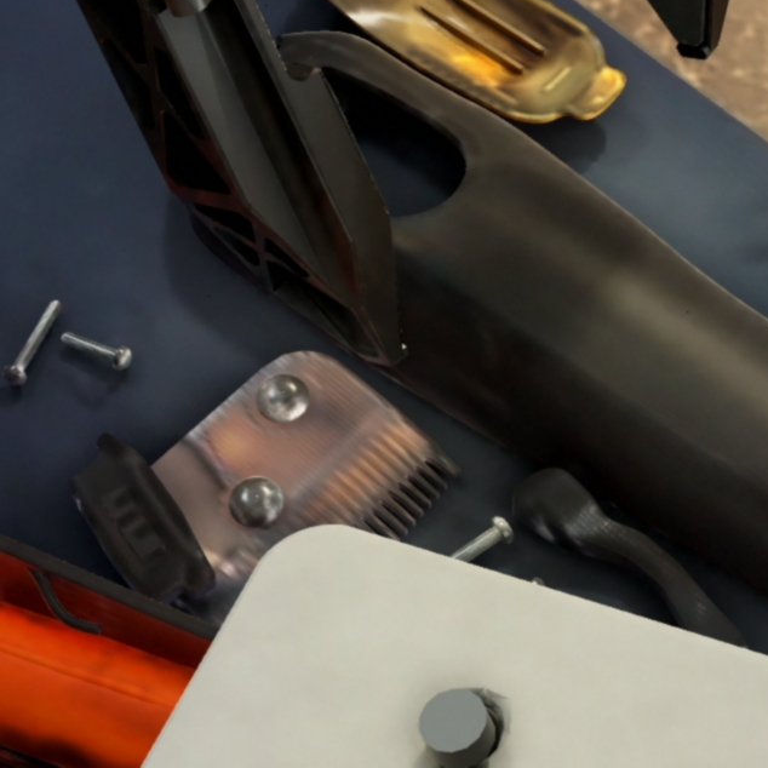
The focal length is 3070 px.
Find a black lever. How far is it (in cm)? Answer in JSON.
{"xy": [540, 499], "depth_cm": 46.3}
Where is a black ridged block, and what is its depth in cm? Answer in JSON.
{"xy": [141, 548], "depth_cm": 45.4}
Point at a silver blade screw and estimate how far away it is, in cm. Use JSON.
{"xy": [281, 401], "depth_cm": 47.4}
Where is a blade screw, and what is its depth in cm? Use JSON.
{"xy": [253, 496], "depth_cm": 46.5}
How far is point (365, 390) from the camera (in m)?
0.478
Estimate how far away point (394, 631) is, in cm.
25.3
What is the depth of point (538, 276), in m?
0.468
